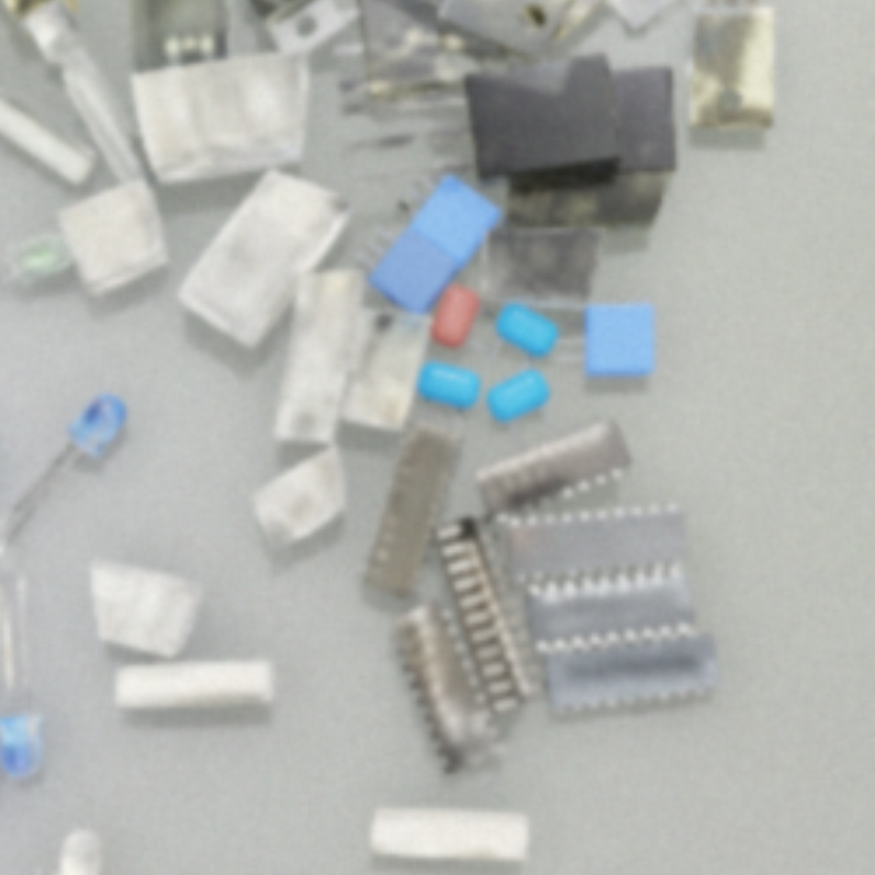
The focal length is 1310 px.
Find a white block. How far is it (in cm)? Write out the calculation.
Position in the image: (470, 841)
Edges: (374, 830), (527, 836)
Size in the image = sqrt((527 - 374)^2 + (836 - 830)^2) = 153 px
Actual size: about 2.1 cm
Distance = focal length * actual size / size in the image = 1310 * 2.1 / 153 = 18.0 cm
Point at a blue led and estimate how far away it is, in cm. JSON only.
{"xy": [106, 414], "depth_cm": 18.9}
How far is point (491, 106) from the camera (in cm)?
18.9
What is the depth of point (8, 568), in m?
0.193
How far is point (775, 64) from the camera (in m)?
0.199
